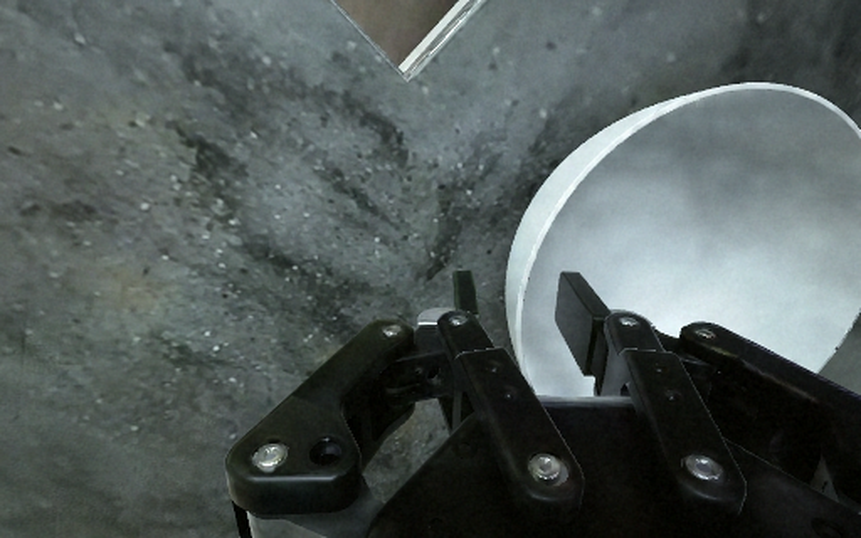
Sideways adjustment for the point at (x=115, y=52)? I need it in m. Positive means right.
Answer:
-0.158
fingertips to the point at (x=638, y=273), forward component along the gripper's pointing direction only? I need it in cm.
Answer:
8.2
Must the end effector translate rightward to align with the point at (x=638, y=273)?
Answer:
yes
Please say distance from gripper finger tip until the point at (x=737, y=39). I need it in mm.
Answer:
179
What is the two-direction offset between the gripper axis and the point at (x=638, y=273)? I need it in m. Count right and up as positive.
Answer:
(0.087, -0.026)
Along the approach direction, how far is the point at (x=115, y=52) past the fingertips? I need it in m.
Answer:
0.042
